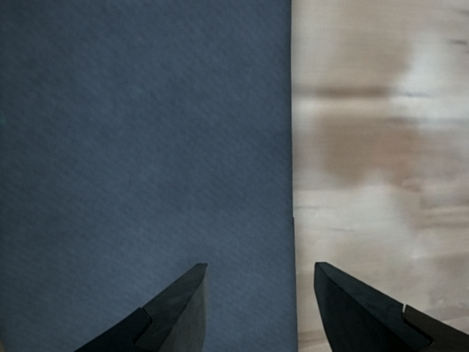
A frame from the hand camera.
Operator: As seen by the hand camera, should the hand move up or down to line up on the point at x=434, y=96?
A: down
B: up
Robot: B
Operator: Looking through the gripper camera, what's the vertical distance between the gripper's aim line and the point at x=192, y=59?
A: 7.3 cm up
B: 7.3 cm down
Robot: A
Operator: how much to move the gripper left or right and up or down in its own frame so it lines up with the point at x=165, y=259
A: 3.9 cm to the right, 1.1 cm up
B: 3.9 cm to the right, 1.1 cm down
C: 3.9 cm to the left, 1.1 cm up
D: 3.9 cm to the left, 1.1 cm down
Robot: D
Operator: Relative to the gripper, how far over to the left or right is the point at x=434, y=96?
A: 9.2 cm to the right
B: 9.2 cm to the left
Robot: A
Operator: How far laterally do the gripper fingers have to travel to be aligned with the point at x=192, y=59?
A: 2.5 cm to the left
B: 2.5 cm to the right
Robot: A
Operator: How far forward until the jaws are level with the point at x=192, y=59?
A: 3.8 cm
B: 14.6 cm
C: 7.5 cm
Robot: A
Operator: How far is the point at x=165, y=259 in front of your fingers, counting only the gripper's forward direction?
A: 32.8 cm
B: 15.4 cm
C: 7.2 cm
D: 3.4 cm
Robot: D
